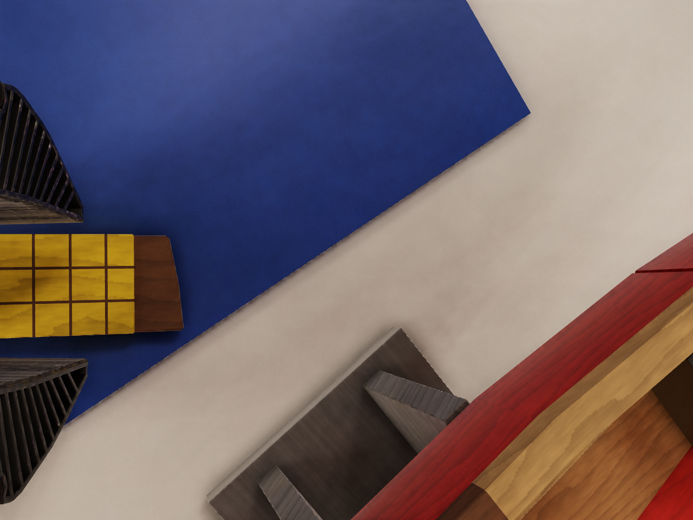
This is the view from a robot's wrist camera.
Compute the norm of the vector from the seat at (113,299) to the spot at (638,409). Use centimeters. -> Straight line: 15.7 cm.
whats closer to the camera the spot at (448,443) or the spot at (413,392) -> Pretty sure it's the spot at (448,443).
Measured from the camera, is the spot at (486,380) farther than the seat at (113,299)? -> Yes.
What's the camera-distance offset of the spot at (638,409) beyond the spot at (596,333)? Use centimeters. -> About 4.0 cm.
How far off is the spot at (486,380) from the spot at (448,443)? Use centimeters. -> About 10.4 cm.
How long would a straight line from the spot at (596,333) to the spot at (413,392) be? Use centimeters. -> I'd say 5.9 cm.
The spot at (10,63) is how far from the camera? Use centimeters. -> The spot at (10,63) sits about 21.5 cm away.
